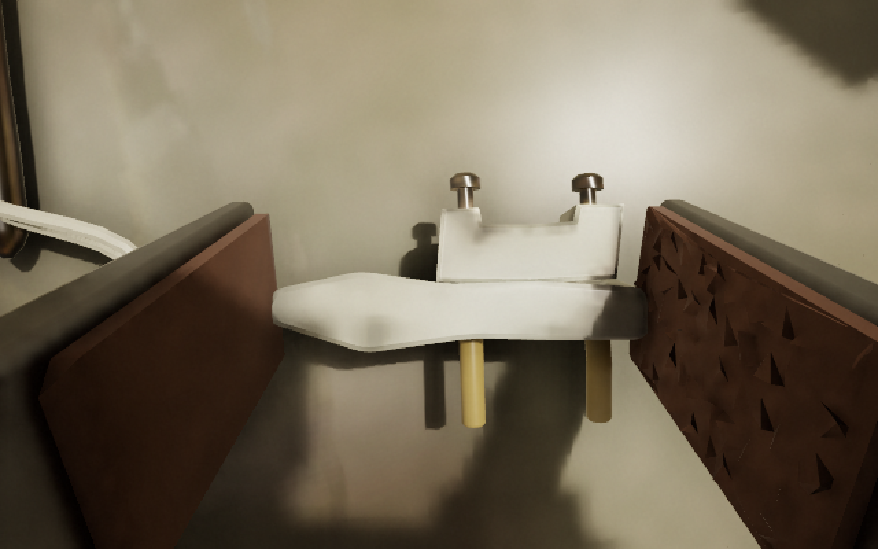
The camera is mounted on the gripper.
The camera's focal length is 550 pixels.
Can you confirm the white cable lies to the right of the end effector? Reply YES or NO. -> NO
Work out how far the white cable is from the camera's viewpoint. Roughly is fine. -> Approx. 0.09 m
